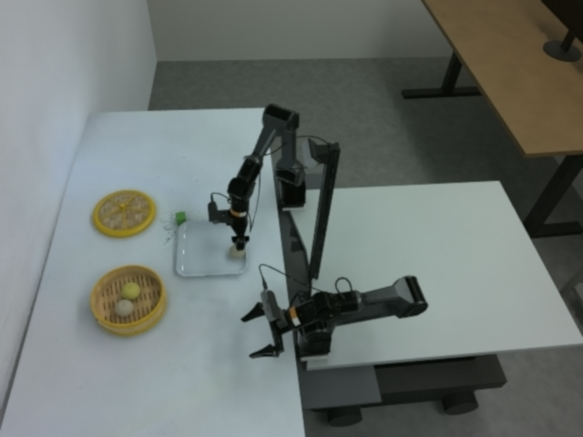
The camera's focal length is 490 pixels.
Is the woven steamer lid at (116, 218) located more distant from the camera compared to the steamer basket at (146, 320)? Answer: yes
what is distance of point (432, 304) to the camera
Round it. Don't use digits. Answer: five feet
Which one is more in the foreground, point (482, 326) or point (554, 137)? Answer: point (482, 326)
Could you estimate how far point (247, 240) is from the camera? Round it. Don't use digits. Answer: five feet
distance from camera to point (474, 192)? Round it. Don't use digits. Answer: six feet
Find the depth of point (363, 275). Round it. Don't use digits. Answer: five feet
